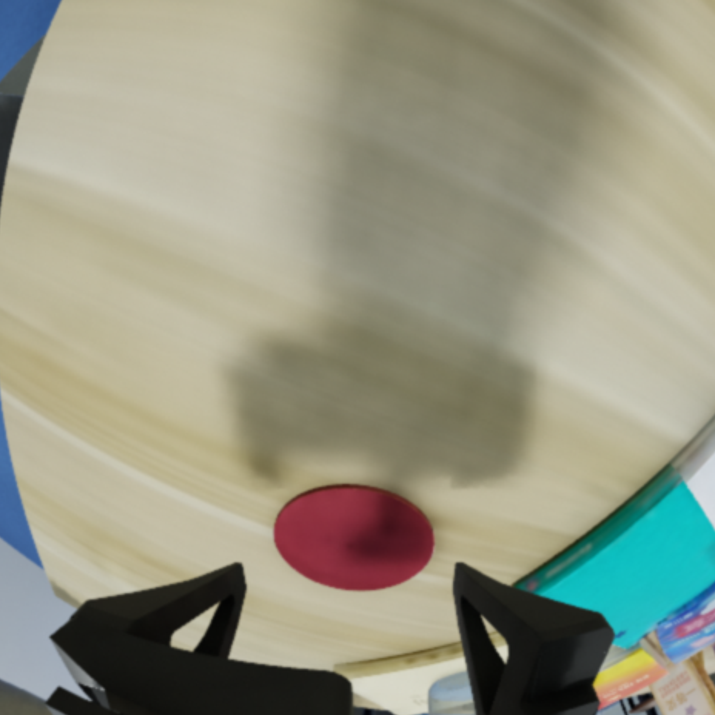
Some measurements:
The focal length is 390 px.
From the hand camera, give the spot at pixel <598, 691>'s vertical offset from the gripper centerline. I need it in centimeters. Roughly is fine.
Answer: Down by 31 centimeters
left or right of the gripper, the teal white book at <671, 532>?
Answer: Right
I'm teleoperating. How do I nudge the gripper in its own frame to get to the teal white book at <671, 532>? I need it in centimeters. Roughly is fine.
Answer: Right by 20 centimeters / down by 3 centimeters / forward by 4 centimeters
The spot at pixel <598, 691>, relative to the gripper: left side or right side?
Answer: Right
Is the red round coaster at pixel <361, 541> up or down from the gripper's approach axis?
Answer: Down
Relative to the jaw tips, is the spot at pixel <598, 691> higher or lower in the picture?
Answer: Lower
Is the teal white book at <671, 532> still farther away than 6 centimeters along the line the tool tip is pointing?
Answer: Nope
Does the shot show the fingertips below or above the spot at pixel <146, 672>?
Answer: Above
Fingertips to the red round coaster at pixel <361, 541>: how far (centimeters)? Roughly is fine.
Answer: About 6 centimeters
